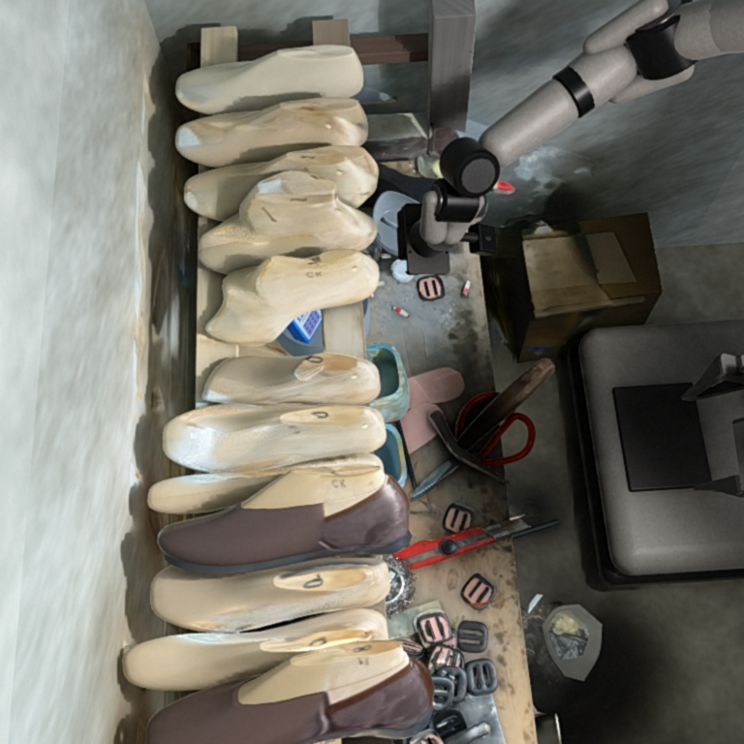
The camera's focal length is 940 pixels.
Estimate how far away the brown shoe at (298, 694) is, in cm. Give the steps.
True size ≈ 26.5 cm
Endpoints: (175, 701), (433, 687)
Apparent size = √((433 - 175)² + (701 - 687)²) = 258 px
Depth = focal length · true size / apparent size = 940 · 26.5 / 258 = 96.6 cm
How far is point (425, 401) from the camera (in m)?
1.39
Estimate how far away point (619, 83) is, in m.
1.18
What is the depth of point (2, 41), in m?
0.79
